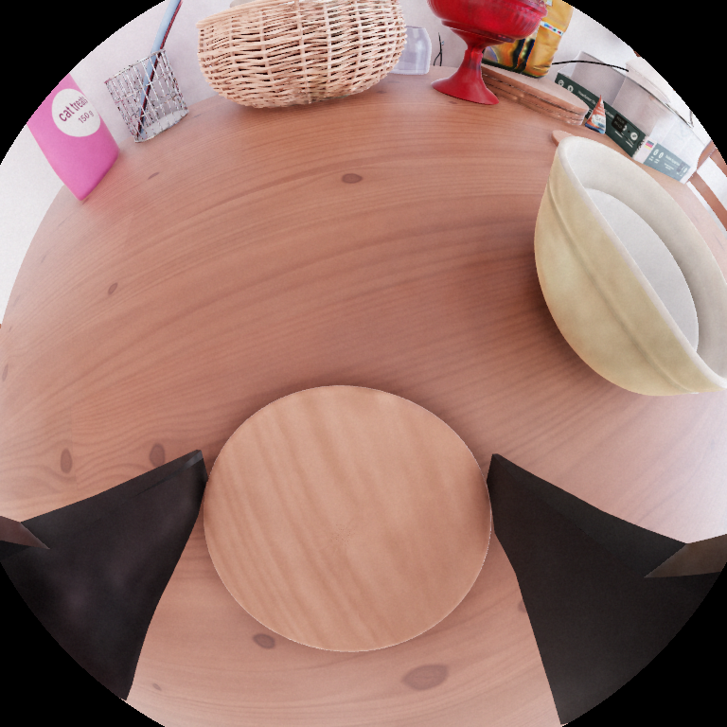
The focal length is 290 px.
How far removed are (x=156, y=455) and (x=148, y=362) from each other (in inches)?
1.67

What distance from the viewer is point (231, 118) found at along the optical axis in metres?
0.181

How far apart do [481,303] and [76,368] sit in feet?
0.700

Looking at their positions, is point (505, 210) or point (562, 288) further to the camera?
point (505, 210)

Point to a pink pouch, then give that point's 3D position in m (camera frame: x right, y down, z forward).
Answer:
(98,177), at (-0.288, -0.202, 0.165)

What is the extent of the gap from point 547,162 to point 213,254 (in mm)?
253

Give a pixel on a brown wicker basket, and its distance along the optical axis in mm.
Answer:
(292, 92), 154 mm

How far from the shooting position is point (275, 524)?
0.228 ft

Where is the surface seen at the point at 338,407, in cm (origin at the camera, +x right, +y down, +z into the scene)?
(-0.7, 1.3, 8.1)

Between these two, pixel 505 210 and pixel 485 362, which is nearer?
pixel 485 362

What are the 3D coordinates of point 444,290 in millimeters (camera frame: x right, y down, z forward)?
(34, -31, 113)

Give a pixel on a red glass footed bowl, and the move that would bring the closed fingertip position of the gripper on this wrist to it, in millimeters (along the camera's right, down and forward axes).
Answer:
[468, 91], offset (114, -316, 109)

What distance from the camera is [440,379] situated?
101mm

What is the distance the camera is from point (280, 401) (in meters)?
0.081

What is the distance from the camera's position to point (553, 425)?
0.312ft

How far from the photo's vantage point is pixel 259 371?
0.336 ft

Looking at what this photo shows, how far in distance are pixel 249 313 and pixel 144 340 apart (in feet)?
0.188

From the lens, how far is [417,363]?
10.3cm

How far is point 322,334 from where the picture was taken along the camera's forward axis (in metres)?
0.107

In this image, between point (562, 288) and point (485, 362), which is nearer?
point (562, 288)

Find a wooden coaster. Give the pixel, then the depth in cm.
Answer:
(362, 479), 7.4 cm

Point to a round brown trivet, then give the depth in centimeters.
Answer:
[508,76], 18.5 centimeters
